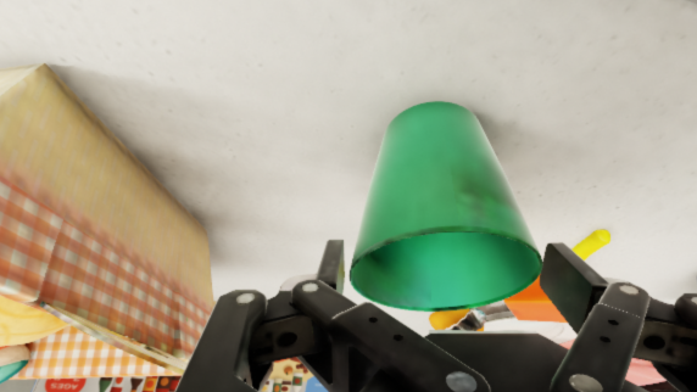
**Figure out whether the green cup @ (470, 255) lies left or right of the hand.**
Right

**how far away is the green cup @ (470, 255) from the camera in this shot**
19.6 centimeters

**If the end effector travels 3.9 centimeters straight along where it's pointed, does it stop short of the yellow toy fry @ (591, 244)? Answer yes or no.**
Yes

**Tell me which is closer to the gripper: pixel (93, 14) or pixel (368, 22).**
Pixel (368, 22)

**How far must the fingertips go to be at pixel (316, 84)?**
9.3 centimeters

